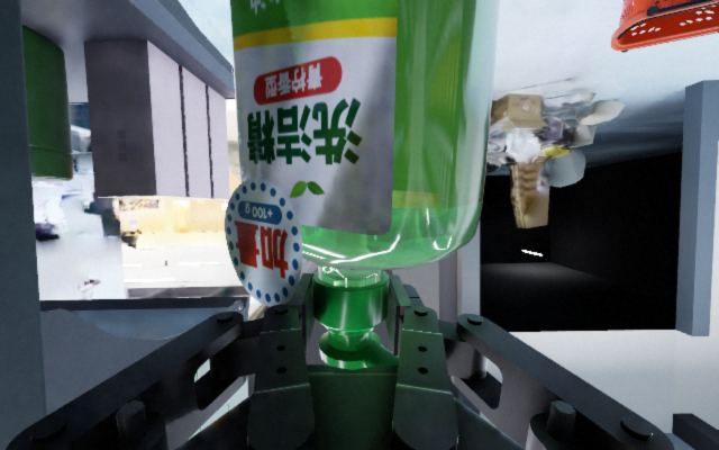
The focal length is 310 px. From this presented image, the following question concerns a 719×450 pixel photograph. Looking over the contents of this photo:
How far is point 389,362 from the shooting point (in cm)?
13.3

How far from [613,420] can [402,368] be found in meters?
0.047

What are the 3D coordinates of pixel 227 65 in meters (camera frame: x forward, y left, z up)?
(0.405, 0.175, 0.210)

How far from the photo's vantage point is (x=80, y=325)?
18.9 centimetres

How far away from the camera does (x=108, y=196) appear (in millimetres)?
294

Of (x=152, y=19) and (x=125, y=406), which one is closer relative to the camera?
(x=125, y=406)

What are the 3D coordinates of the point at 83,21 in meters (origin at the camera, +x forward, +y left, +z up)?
(0.257, 0.232, 0.170)

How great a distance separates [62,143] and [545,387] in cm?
40.3

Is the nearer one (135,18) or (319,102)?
(319,102)

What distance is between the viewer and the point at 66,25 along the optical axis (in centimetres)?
26.1

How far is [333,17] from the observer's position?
0.296 ft

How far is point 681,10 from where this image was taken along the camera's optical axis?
4.030 feet

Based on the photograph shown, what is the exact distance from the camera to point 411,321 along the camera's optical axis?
0.108 meters

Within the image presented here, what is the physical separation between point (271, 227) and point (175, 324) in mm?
351

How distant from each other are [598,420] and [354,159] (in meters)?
0.088

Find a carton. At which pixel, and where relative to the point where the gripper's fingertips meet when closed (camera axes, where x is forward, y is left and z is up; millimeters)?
[119, 71], offset (134, 220, 179)

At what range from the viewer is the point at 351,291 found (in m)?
0.127

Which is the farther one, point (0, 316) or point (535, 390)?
point (0, 316)
